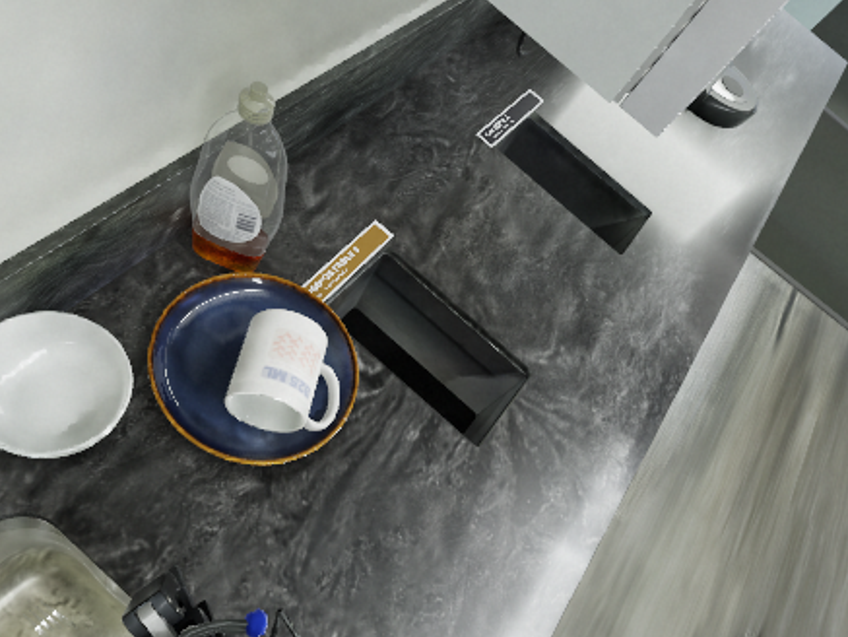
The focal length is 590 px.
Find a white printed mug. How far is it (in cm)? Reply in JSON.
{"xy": [260, 387], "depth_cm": 53.7}
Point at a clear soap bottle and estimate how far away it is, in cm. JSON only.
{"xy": [249, 185], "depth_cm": 56.4}
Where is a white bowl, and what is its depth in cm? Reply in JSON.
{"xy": [66, 385], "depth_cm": 56.8}
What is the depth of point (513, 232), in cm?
85.7
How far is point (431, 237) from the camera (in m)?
0.80
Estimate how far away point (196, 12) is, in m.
0.47
